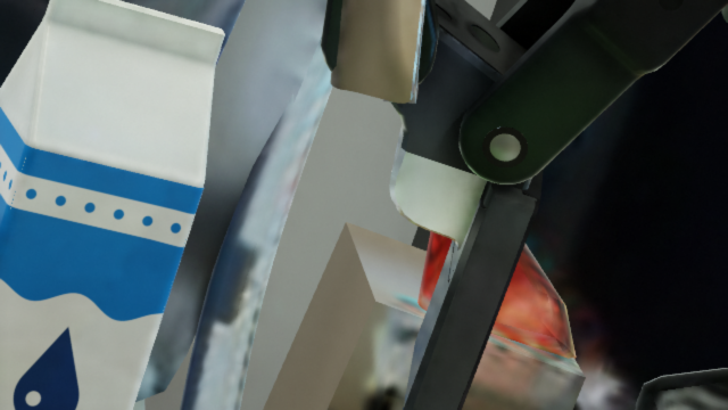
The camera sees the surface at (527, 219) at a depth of 37.3 centimeters.
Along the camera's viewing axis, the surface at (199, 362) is 130.9 centimeters out.
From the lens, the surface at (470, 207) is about 37.6 centimeters away.
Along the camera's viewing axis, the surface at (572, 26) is 35.8 centimeters out.
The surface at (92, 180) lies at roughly 58.4 centimeters from the camera.
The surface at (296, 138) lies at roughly 131.4 centimeters from the camera.
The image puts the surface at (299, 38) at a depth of 131.3 centimeters.
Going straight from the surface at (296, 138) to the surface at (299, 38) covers 4.6 centimeters.
